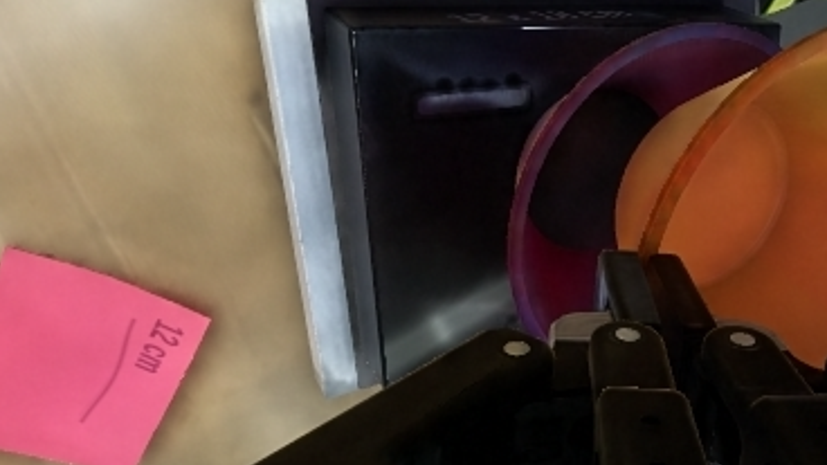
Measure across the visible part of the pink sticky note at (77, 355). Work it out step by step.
Real size ≈ 7.1 cm
Edge pixels: (37, 455), (110, 276)
Apparent size = √((110 − 37)² + (455 − 276)²) = 193 px
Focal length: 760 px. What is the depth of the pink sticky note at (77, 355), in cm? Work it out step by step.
Depth = focal length × real size / apparent size = 760 × 7.1 / 193 = 28.0 cm
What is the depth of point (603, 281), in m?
0.156
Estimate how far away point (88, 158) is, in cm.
25.2
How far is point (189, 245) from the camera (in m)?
0.276
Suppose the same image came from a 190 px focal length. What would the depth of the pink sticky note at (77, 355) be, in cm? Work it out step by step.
Depth = focal length × real size / apparent size = 190 × 7.1 / 193 = 7.0 cm
